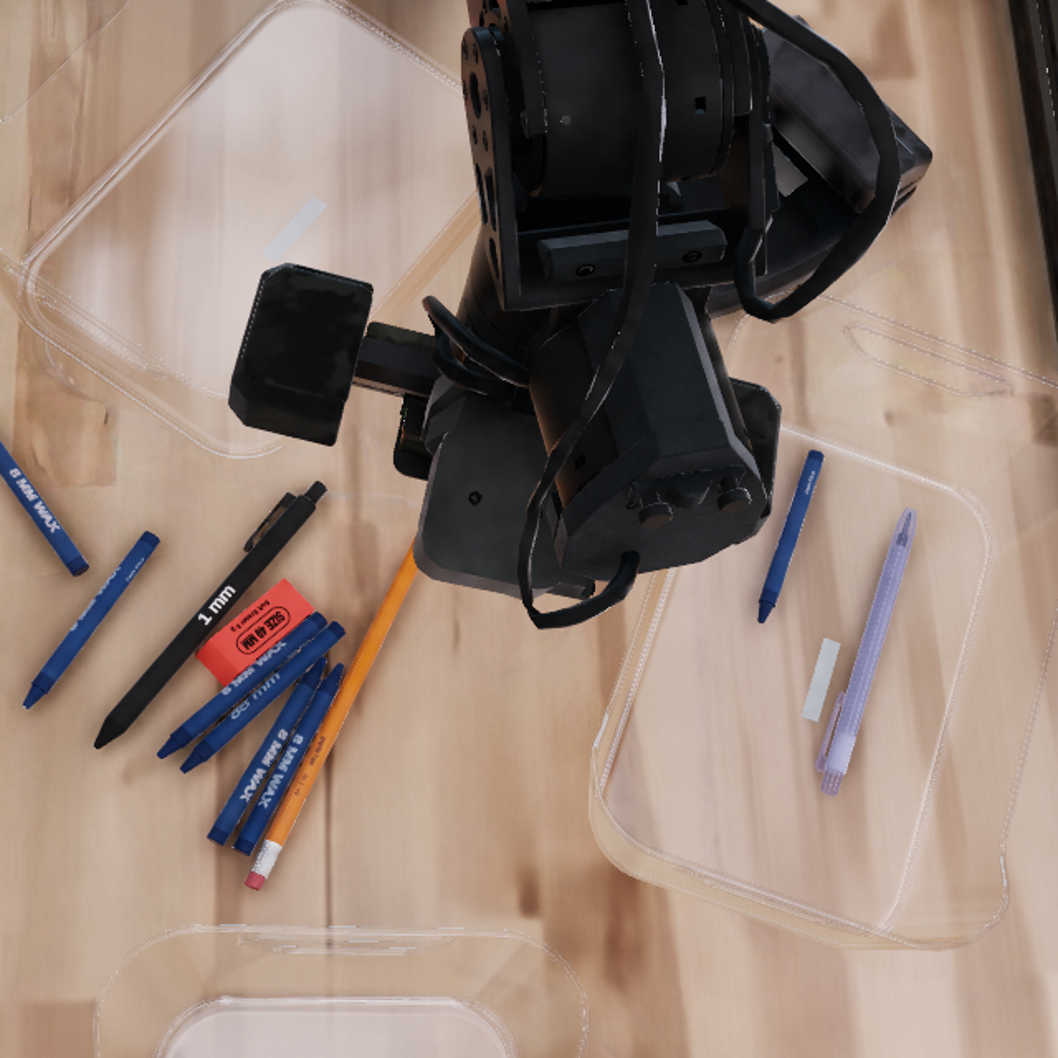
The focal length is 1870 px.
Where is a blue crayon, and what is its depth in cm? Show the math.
Location: (278, 685)
Endpoints: (182, 771), (340, 626)
Size in the image = √((340 - 182)² + (771 - 626)²) = 214 px
Actual size ≈ 8.8 cm
Depth = focal length × actual size / size in the image = 1870 × 8.8 / 214 = 76.9 cm
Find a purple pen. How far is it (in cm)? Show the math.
Location: (890, 577)
Endpoints: (823, 791), (913, 509)
Size in the image = √((913 - 823)² + (791 - 509)²) = 296 px
Actual size ≈ 14.1 cm
Depth = focal length × actual size / size in the image = 1870 × 14.1 / 296 = 89.1 cm
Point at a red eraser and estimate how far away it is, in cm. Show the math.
Location: (250, 633)
Endpoints: (208, 671), (299, 593)
Size in the image = √((299 - 208)² + (671 - 593)²) = 120 px
Actual size ≈ 5.0 cm
Depth = focal length × actual size / size in the image = 1870 × 5.0 / 120 = 77.9 cm
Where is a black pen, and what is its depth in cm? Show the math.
Location: (235, 586)
Endpoints: (94, 742), (318, 481)
Size in the image = √((318 - 94)² + (742 - 481)²) = 344 px
Actual size ≈ 14.5 cm
Depth = focal length × actual size / size in the image = 1870 × 14.5 / 344 = 78.8 cm
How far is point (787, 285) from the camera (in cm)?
89.7
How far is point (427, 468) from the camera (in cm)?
64.6
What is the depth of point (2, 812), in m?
0.753
